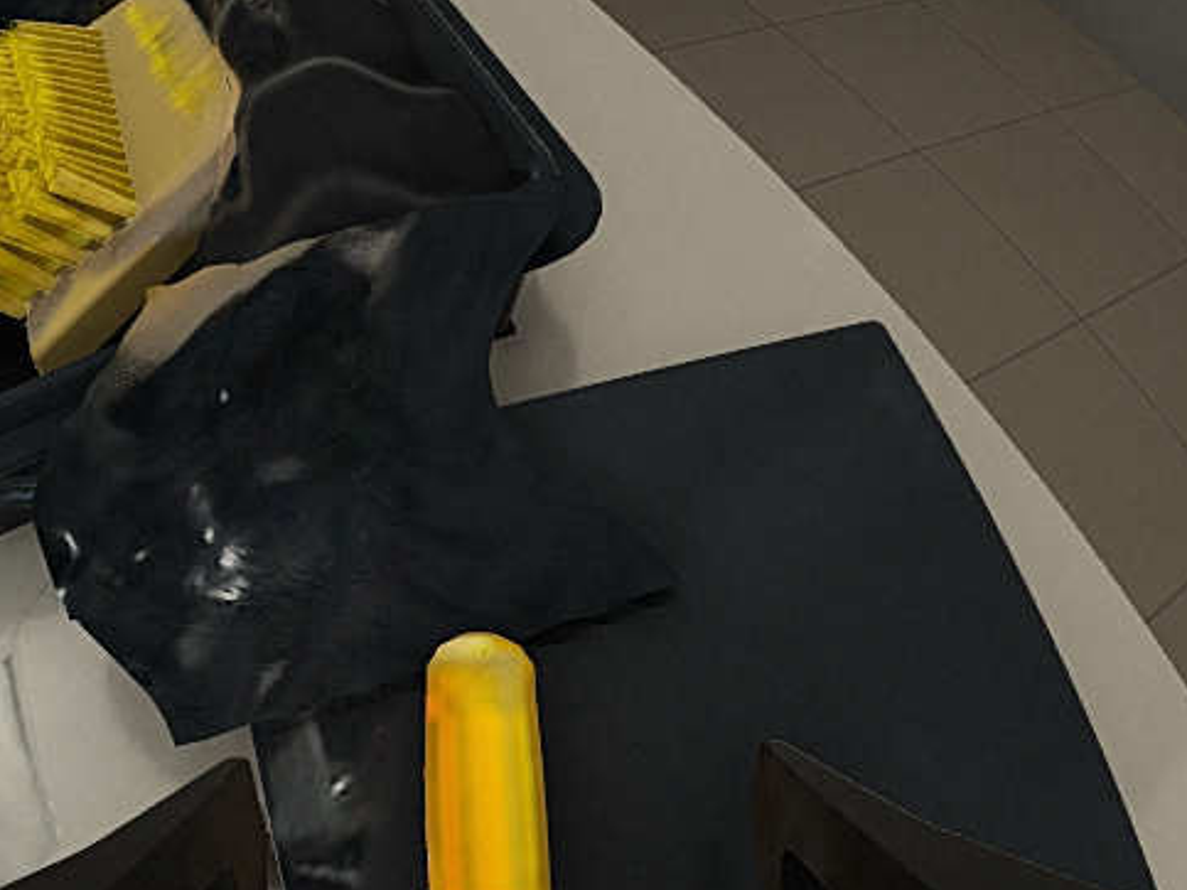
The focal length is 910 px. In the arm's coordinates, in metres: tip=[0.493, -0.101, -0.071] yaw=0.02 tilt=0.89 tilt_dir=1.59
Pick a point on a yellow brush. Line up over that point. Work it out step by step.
Yellow brush: at (38, 175)
Where the gripper would land: (506, 805)
Offset right in the image ≈ -0.113 m
Offset up in the image ≈ 0.147 m
Image right, in the arm's axes = (cos(yaw), sin(yaw)) = (cos(0.02), sin(0.02)) = (1.000, 0.020)
Image up, in the arm's axes = (-sin(yaw), cos(yaw)) = (-0.020, 1.000)
Move = offset right * image right + offset up * image up = -0.113 * (1.000, 0.020) + 0.147 * (-0.020, 1.000) = (-0.116, 0.145) m
Goal = tip + move = (0.493, -0.101) + (-0.116, 0.145) = (0.377, 0.044) m
Length of the move = sqrt((-0.116)^2 + 0.145^2) = 0.186 m
Lined up already (within 0.02 m)? 0.186 >= 0.02, so no
